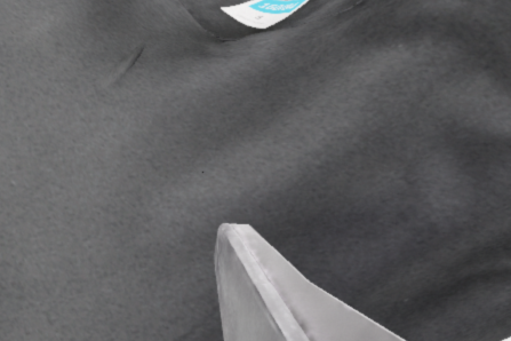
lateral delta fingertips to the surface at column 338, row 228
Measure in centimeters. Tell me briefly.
6.9 cm right or so.

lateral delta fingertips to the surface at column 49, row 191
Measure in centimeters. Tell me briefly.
2.1 cm left or so.

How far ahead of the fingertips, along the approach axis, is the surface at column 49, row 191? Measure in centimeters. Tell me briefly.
Estimated 6.3 cm.

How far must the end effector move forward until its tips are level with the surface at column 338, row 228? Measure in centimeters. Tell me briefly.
5.3 cm along the approach axis.

